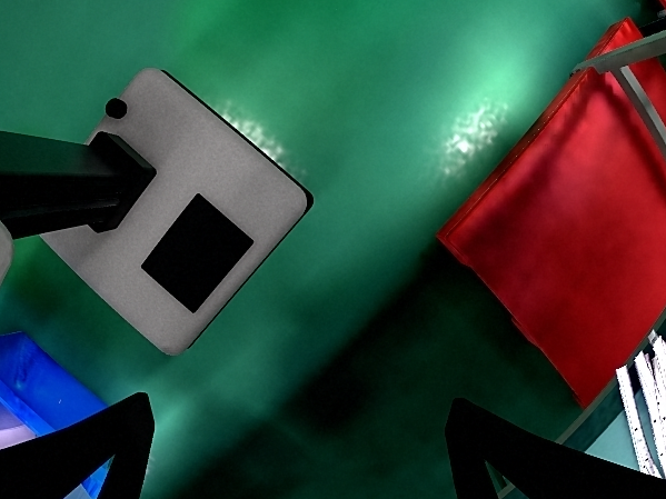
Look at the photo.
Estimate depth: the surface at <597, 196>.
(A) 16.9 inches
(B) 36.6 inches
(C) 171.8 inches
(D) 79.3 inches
(B)
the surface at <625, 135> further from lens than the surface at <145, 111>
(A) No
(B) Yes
(B)
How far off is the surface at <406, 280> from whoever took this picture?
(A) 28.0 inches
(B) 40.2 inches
(B)
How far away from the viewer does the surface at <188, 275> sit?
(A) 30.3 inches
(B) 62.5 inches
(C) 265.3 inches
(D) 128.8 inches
(A)
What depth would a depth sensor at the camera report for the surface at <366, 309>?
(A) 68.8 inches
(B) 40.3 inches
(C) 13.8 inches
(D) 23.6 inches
(B)
